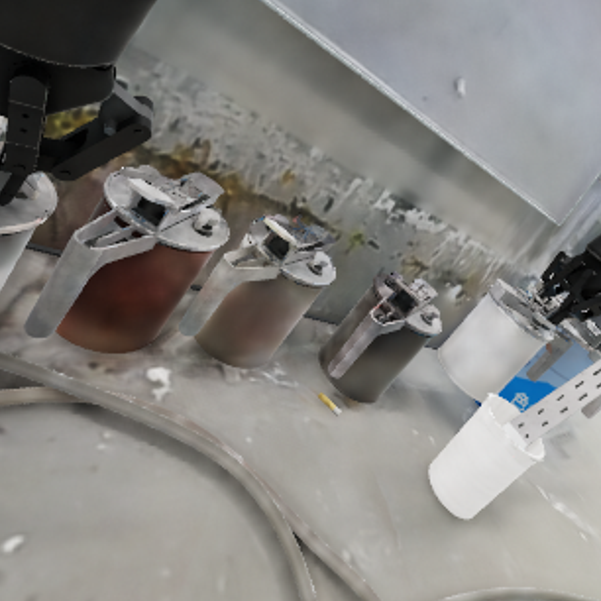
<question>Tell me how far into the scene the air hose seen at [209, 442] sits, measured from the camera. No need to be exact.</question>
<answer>Looks like 43 cm.</answer>
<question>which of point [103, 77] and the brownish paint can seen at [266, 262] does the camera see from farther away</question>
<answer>the brownish paint can seen at [266, 262]</answer>
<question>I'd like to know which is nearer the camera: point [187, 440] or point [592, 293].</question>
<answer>Pretty sure it's point [187, 440].</answer>
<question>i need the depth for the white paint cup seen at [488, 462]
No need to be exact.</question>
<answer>Close to 51 cm.</answer>
